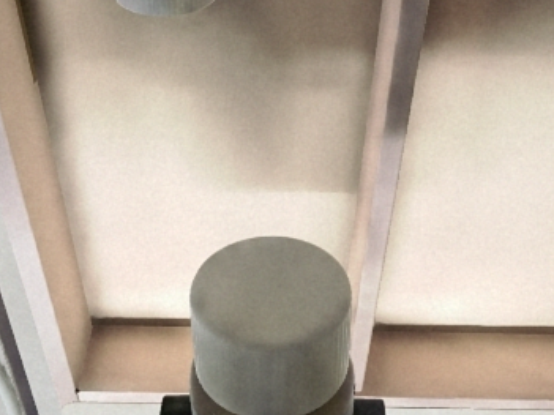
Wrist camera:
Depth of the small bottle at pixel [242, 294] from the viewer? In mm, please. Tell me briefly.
Close to 91 mm.
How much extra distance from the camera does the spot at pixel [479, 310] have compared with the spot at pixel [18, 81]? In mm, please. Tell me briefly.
68 mm, approximately.
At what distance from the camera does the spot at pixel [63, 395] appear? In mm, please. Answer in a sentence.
It's roughly 219 mm from the lens.
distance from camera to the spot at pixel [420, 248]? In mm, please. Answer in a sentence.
That's 212 mm.
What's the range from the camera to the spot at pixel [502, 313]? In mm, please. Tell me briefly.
Somewhere near 231 mm.
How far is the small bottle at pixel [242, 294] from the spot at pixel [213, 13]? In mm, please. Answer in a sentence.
I'd say 91 mm.
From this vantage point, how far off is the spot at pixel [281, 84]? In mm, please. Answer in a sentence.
The depth is 175 mm.
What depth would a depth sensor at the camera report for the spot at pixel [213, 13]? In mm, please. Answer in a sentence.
It's roughly 163 mm from the lens.
